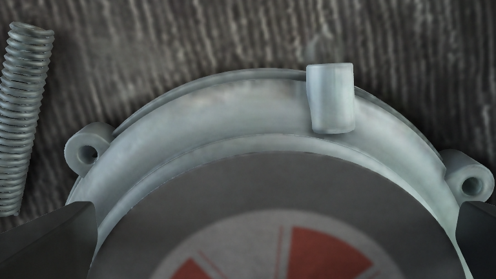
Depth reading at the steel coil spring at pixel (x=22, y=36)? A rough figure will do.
13 cm
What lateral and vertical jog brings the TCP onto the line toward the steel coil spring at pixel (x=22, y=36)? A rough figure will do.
7 cm left and 4 cm up
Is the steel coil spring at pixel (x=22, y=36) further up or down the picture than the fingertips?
up
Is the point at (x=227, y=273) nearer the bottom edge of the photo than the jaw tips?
yes
